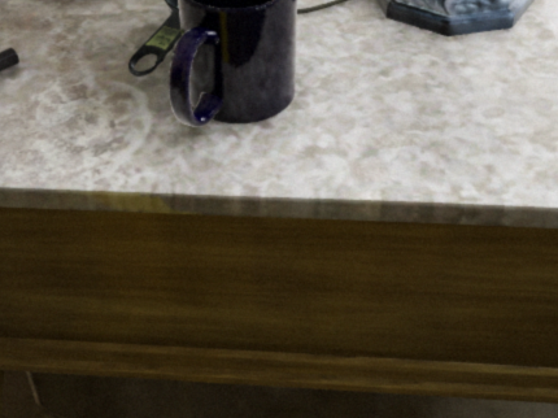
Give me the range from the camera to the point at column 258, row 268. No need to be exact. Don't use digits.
Sixty-four centimetres
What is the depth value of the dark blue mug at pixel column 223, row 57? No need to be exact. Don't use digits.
Fifty-six centimetres
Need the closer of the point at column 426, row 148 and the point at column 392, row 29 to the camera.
The point at column 426, row 148
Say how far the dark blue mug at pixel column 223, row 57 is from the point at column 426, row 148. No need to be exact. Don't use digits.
Fifteen centimetres
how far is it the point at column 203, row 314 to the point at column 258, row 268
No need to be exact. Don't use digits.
Seven centimetres
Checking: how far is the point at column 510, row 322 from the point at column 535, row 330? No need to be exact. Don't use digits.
Two centimetres
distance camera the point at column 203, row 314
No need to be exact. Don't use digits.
Sixty-eight centimetres
